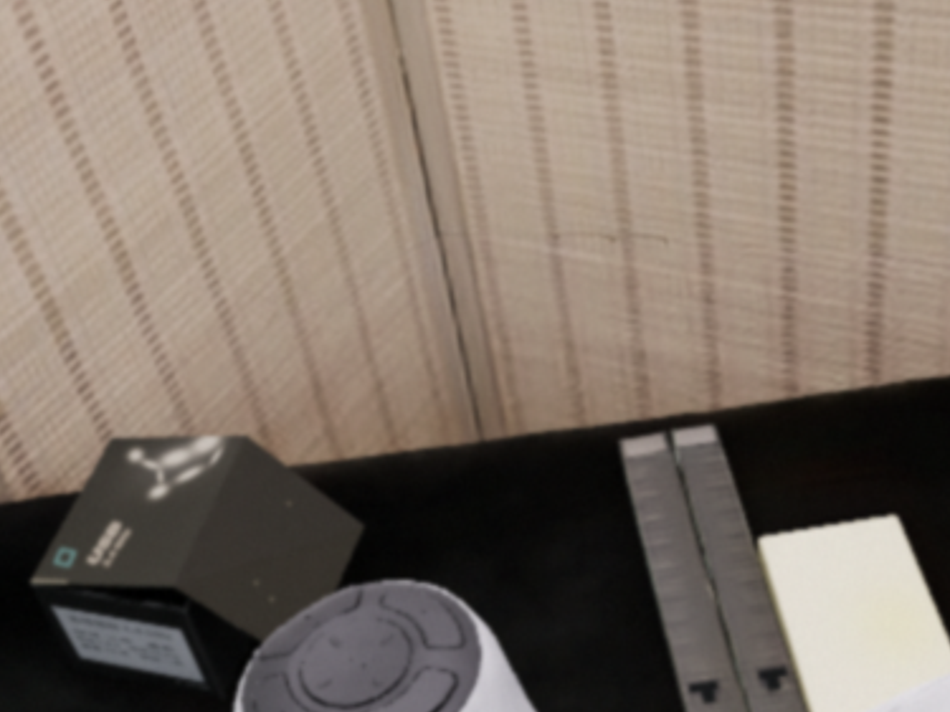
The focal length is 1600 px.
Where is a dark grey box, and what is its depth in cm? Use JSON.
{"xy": [135, 578], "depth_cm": 84.1}
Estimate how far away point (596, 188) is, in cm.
129.4
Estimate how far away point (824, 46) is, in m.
1.09
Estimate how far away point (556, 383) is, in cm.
148.1
